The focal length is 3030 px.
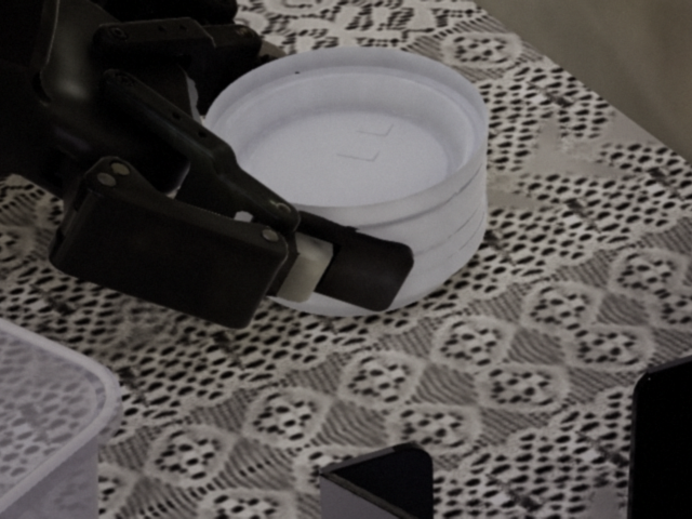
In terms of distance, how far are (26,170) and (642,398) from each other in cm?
21.0

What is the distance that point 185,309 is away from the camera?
0.81 m

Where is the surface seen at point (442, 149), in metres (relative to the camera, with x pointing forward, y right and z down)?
(0.887, 0.028, -0.032)

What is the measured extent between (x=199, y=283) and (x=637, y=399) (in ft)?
0.53

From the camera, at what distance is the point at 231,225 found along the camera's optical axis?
810 mm

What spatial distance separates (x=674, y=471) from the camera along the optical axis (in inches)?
28.00

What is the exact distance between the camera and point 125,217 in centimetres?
79.6

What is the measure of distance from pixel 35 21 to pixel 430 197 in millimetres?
122

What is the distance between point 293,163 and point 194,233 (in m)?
0.09

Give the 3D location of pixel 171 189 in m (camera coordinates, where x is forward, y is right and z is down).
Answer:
(0.850, -0.049, -0.020)

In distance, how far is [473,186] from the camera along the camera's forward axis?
864mm

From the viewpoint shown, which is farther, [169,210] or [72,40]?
[72,40]

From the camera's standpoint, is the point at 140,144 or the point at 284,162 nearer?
the point at 140,144

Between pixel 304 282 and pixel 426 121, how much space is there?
0.09m

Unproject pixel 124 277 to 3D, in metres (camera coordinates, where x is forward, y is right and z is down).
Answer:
(0.807, -0.059, 0.005)

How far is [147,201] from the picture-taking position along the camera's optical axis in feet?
2.62

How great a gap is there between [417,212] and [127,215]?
9.9cm

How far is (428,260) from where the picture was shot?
0.86 metres

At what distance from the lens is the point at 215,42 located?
2.925 ft

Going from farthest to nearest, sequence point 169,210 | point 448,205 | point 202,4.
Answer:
1. point 202,4
2. point 448,205
3. point 169,210

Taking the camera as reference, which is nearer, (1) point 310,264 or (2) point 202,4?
(1) point 310,264

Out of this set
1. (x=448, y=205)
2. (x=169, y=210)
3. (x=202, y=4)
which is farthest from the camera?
(x=202, y=4)

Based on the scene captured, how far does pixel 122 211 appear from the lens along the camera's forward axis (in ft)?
2.61
